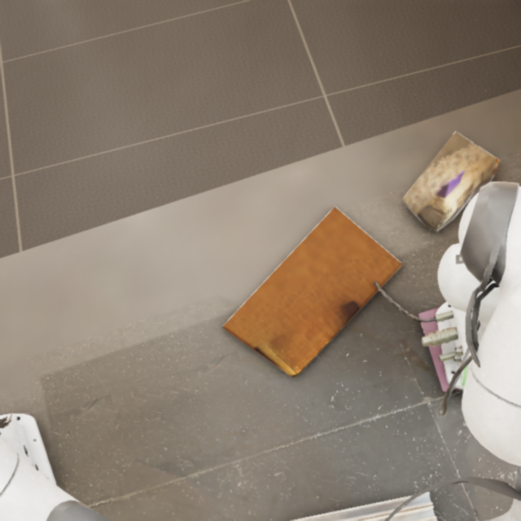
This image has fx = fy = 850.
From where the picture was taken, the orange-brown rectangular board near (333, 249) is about 1.68 m away.
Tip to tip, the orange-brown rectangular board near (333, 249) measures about 0.33 m.
